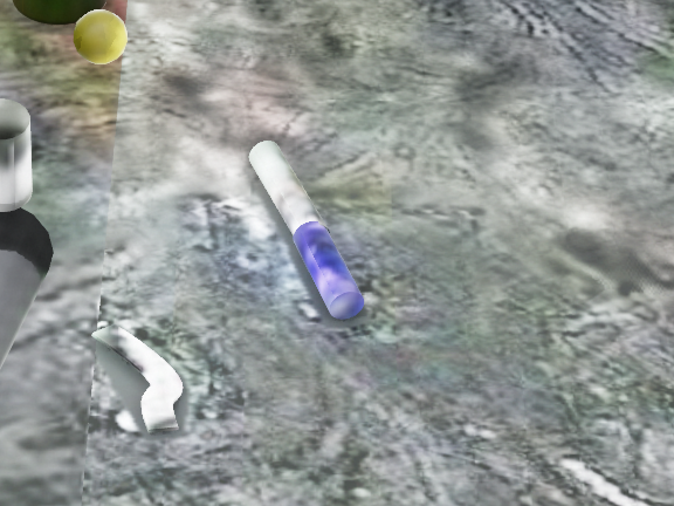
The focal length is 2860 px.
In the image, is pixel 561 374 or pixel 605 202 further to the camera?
pixel 605 202

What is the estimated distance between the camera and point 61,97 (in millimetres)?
1556

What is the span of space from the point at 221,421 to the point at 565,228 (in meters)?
0.231

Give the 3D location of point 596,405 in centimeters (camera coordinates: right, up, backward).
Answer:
(12.5, -7.4, -137.7)

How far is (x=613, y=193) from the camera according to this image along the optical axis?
150.6 centimetres

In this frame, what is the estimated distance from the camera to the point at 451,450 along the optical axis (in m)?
1.350

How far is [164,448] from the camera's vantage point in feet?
4.411

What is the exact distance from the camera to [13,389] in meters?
1.372

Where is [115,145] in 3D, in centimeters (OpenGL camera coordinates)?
(-11.8, 5.7, -152.4)

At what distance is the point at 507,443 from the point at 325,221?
0.186m

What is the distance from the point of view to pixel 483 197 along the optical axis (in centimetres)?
150.0

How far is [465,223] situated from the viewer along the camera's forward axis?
4.865ft

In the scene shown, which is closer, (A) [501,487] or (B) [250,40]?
(A) [501,487]

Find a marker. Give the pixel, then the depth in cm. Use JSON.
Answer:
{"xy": [289, 199], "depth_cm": 146.6}

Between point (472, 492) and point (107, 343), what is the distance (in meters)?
0.198

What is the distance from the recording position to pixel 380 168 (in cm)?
151.7

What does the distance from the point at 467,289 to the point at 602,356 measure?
0.265 ft

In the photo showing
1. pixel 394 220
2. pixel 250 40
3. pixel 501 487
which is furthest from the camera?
pixel 250 40
